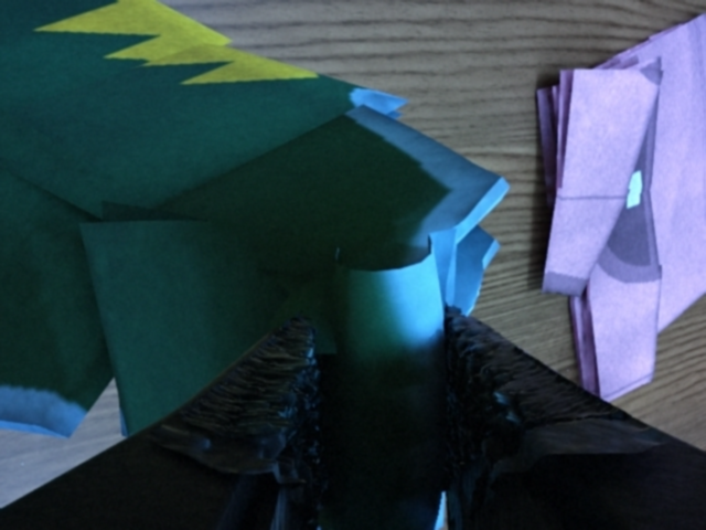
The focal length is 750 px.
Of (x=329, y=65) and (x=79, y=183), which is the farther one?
(x=329, y=65)

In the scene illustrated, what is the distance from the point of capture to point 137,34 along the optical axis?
9.44 inches

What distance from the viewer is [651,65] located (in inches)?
19.97

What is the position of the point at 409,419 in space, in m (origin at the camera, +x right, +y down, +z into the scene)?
(0.006, 0.015, 0.073)

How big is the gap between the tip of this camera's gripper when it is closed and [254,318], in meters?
0.028

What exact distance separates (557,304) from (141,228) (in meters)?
0.467

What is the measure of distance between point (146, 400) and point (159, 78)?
0.111m

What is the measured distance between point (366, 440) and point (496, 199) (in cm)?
5.1

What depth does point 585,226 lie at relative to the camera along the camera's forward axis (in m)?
0.514

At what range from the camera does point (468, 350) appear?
0.226 feet

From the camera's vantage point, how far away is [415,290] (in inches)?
3.04

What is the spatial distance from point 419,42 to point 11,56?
263 mm

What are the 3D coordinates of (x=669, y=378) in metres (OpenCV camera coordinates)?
(0.284, 0.102, 0.678)

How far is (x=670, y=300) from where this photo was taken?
0.648 metres

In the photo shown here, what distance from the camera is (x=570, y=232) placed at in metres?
0.511

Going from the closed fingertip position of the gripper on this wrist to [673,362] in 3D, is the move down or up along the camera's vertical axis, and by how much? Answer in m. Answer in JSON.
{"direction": "down", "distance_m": 0.076}

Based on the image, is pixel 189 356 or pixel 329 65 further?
pixel 329 65

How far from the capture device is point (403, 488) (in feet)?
0.245

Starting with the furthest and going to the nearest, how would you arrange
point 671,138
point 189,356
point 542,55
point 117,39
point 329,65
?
point 671,138
point 542,55
point 329,65
point 117,39
point 189,356

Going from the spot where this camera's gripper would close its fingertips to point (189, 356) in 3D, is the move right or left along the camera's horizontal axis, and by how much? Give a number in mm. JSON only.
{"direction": "left", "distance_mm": 31}

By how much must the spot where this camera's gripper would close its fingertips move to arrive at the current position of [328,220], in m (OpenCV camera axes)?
(-0.007, -0.019, 0.023)

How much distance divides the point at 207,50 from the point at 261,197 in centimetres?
11.4

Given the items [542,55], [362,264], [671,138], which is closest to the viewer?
[362,264]

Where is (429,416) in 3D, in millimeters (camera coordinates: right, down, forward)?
(8, 15, 74)

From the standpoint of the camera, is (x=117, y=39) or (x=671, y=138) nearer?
(x=117, y=39)

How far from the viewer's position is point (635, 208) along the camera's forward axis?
21.19 inches
